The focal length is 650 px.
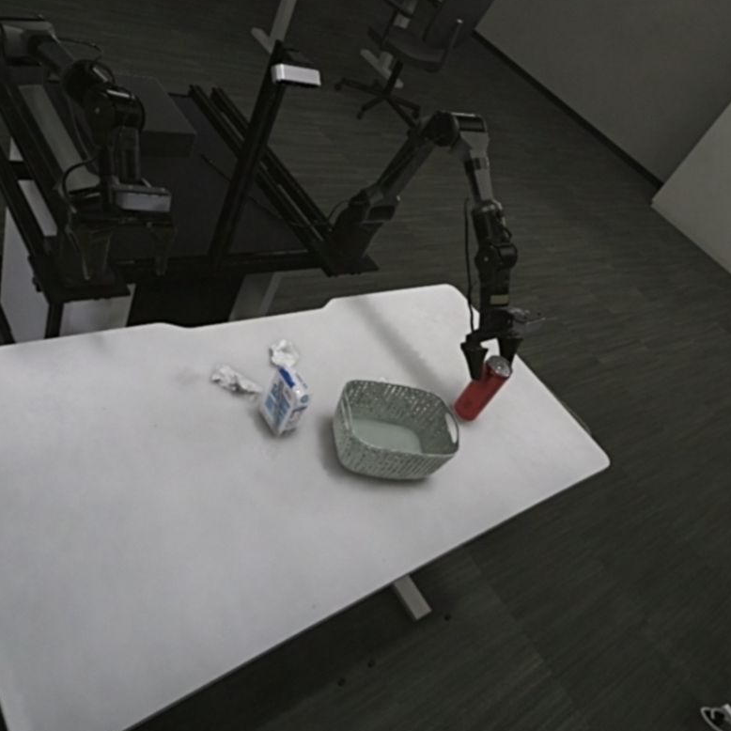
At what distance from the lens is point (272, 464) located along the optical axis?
1070 millimetres

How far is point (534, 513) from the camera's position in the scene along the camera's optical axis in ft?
7.68

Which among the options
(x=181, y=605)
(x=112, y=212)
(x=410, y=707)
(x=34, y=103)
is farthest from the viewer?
(x=410, y=707)

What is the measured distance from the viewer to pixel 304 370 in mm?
1254

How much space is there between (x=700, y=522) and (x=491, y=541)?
43.27 inches

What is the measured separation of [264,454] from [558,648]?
137.0 cm

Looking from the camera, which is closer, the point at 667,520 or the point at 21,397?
the point at 21,397

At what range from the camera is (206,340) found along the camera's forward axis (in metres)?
1.20

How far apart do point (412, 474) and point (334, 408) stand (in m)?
0.19

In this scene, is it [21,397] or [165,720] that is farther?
[165,720]

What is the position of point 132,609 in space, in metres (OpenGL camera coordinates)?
(-0.294, -0.307, -0.826)

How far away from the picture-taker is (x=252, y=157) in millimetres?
1197

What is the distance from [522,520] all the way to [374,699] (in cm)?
88.6

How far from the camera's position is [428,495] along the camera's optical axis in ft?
3.82

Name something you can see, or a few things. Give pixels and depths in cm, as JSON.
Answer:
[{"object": "green basket", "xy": [358, 447], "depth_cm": 106.7}, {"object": "red soda can", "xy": [498, 373], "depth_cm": 125.0}]

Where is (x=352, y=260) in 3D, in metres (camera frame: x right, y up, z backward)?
(-0.029, 0.241, -1.496)

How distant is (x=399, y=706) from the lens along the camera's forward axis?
1.67 metres

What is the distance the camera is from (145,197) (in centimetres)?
88.6
